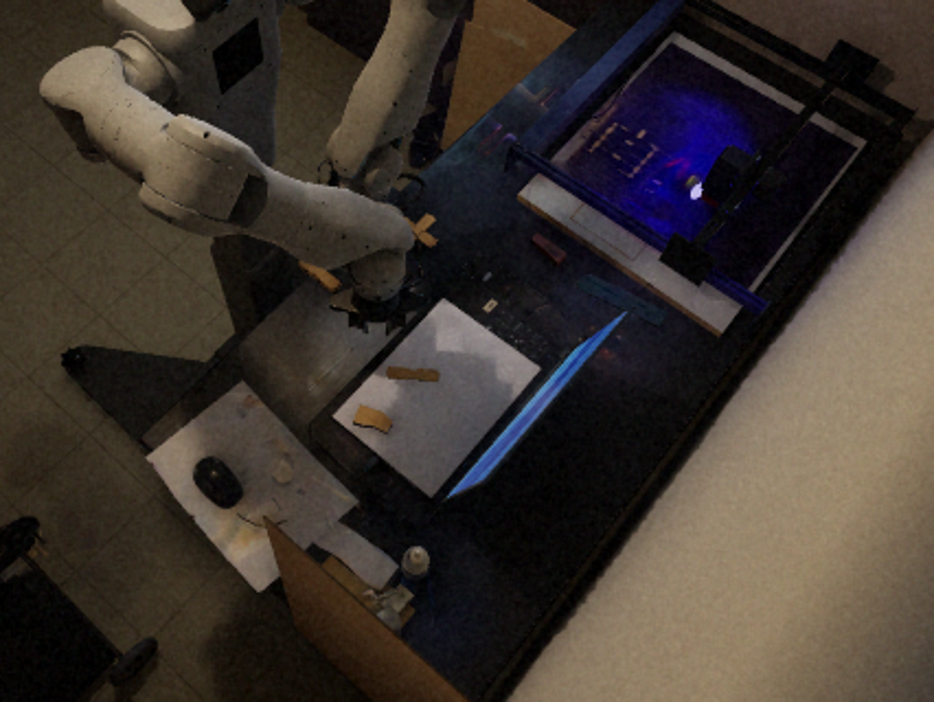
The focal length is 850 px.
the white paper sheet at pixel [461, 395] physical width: 0.29 meters
